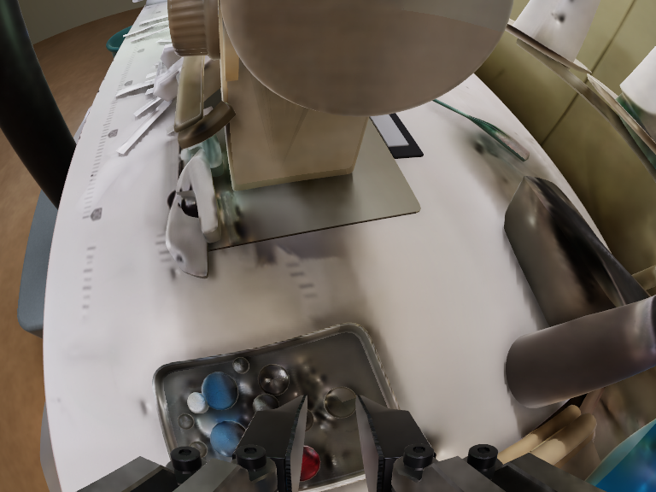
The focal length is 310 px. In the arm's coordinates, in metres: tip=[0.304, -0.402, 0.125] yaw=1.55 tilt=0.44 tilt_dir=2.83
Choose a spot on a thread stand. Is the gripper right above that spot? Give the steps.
Thread stand: at (594, 102)
Where the gripper would land: (318, 403)
Error right in the image: about 0.219 m
Error up in the image: about 0.190 m
Image right, in the arm's axes = (cos(yaw), sin(yaw)) = (cos(1.55), sin(1.55)) = (0.021, 1.000)
Image up, in the arm's axes = (-sin(yaw), cos(yaw)) = (-1.000, 0.021)
Move = error right * image right + error up * image up = 0.219 * (0.021, 1.000) + 0.190 * (-1.000, 0.021) = (-0.185, 0.223) m
New position = tip + move = (0.304, -0.402) + (-0.185, 0.223) = (0.119, -0.179) m
Length of the move = sqrt((-0.185)^2 + 0.223^2) = 0.290 m
Lined up (within 0.02 m)? 0.290 >= 0.02, so no
